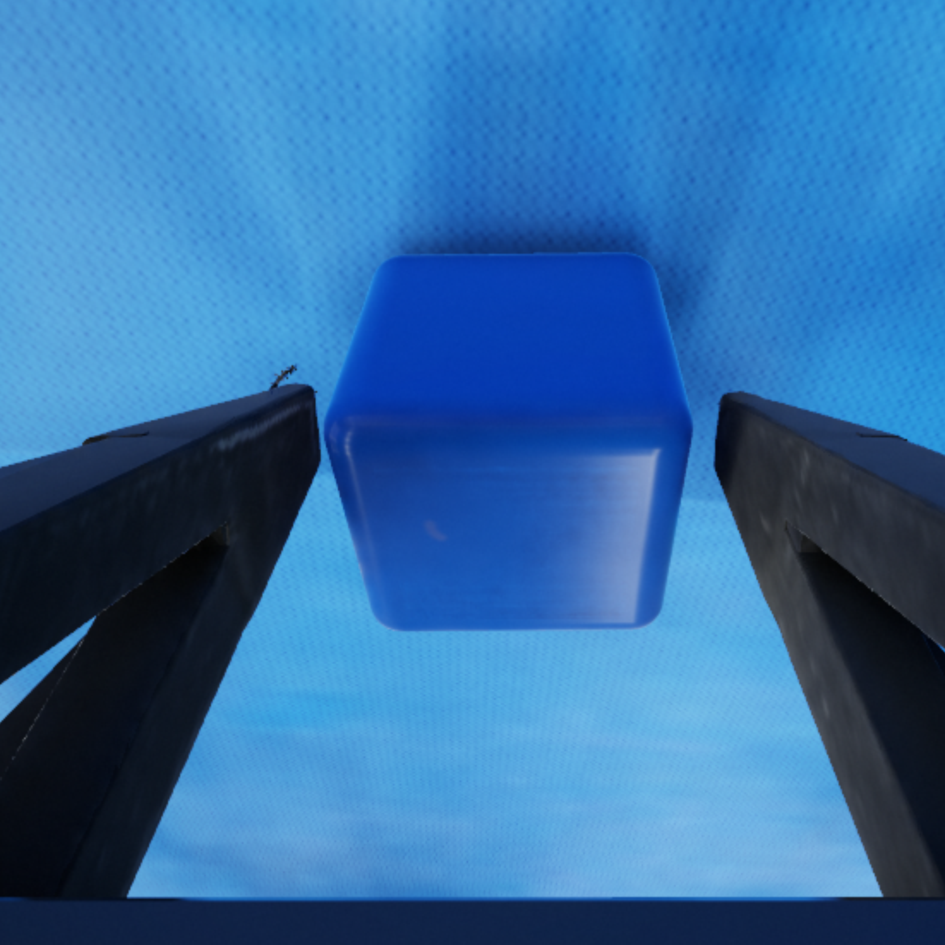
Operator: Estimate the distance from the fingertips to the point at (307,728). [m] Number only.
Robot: 0.14
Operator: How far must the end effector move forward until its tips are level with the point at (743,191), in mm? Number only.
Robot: 11
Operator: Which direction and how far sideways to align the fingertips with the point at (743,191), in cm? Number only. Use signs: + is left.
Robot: -3
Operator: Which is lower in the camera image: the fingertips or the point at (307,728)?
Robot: the point at (307,728)
